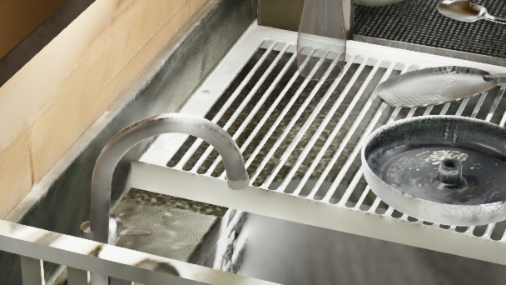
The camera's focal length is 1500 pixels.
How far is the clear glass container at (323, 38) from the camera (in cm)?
177.3
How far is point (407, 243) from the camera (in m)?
1.529
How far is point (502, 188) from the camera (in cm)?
158.3
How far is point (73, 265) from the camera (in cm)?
116.1
